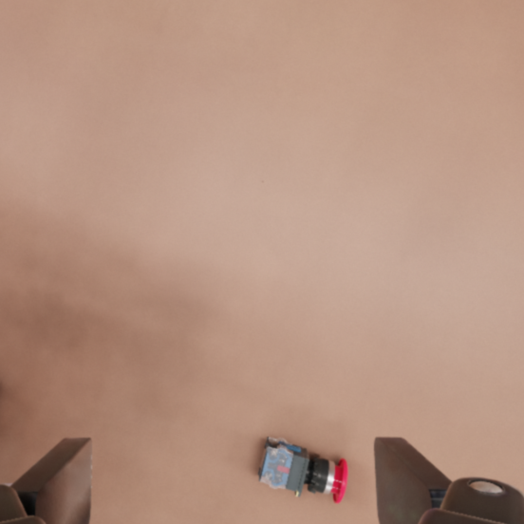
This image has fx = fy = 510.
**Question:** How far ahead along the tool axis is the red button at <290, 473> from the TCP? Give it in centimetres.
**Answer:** 34.5

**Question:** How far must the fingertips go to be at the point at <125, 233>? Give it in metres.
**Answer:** 0.393

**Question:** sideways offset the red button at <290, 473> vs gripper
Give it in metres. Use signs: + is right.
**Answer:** 0.051

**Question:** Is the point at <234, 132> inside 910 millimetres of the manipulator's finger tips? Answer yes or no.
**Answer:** yes

